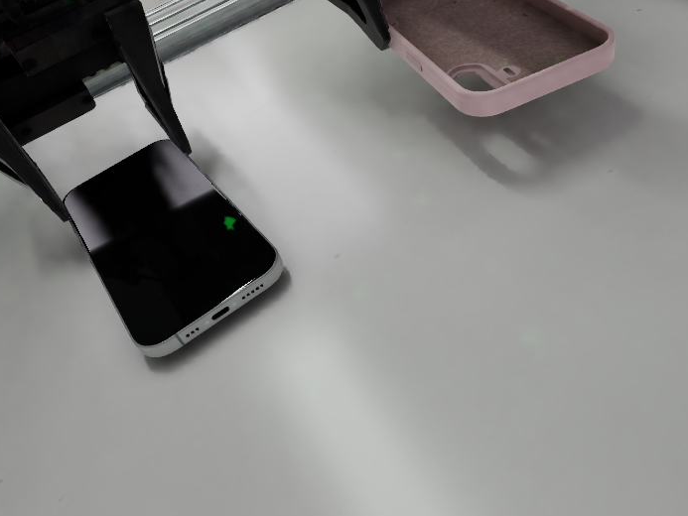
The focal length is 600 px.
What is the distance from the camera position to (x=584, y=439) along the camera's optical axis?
0.576 feet

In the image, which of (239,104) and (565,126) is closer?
(565,126)

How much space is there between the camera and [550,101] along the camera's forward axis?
0.301 m

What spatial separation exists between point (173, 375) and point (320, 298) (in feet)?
0.222

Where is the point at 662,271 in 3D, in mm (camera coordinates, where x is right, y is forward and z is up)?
(112, 209, -5)

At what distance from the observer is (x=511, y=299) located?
8.67 inches

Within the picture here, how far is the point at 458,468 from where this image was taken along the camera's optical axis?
18.1 centimetres

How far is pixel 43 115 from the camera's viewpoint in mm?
356

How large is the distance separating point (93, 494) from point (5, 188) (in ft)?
0.935

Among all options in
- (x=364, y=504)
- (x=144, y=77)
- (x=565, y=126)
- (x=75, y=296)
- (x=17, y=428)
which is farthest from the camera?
(x=144, y=77)

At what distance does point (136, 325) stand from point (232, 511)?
9.6 centimetres

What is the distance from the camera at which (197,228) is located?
0.287 meters

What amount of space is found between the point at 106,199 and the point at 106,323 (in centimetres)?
7.8

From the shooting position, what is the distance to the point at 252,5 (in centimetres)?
52.4

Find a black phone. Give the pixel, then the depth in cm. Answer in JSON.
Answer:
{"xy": [206, 258], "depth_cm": 27.1}

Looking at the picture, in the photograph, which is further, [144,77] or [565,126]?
[144,77]

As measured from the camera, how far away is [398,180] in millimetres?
292

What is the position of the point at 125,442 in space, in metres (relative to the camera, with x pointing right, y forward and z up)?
(-0.083, 0.227, -0.070)
